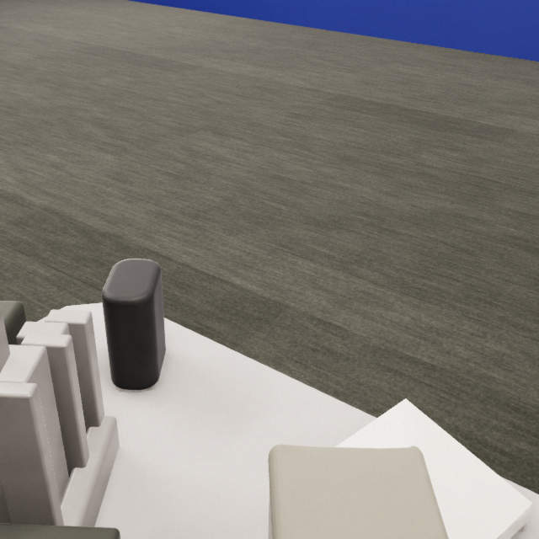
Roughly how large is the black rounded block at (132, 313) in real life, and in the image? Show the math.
Actual size: about 11.9 cm
Edges: (129, 259), (137, 389)
Size in pixels = sqrt((137 - 129)^2 + (389 - 259)^2) = 130 px
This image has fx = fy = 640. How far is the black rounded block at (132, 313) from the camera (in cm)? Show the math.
Distance from the camera = focal length * actual size / size in pixels = 640 * 11.9 / 130 = 58.6 cm
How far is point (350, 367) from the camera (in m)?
1.472
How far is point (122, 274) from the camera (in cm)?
56.8
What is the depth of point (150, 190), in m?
2.328
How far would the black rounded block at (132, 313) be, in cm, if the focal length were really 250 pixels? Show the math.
Distance from the camera = focal length * actual size / size in pixels = 250 * 11.9 / 130 = 22.9 cm
